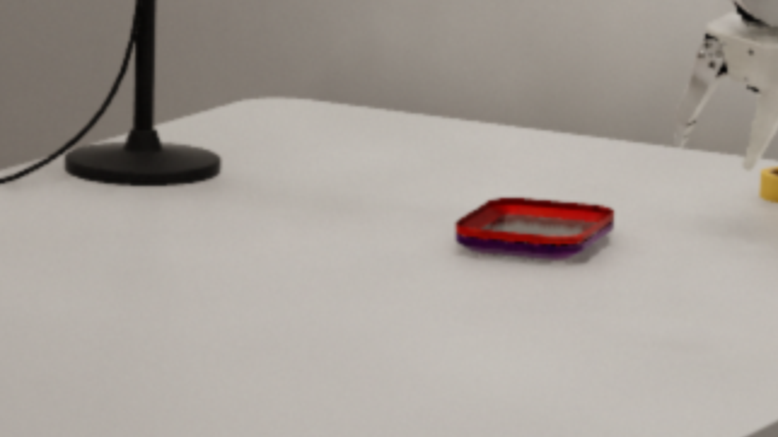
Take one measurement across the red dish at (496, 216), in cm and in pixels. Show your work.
Physical size ≈ 9.4 cm
Edge pixels: (464, 215), (601, 227)
Size in pixels = √((601 − 464)² + (227 − 215)²) = 138 px
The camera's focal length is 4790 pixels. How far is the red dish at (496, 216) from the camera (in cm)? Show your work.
Distance = focal length × physical size / size in pixels = 4790 × 9.4 / 138 = 326.3 cm
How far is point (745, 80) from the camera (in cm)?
322.9
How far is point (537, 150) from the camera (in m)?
3.501
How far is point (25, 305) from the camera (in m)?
2.957
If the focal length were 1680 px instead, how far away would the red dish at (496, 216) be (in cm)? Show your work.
Distance = focal length × physical size / size in pixels = 1680 × 9.4 / 138 = 114.4 cm
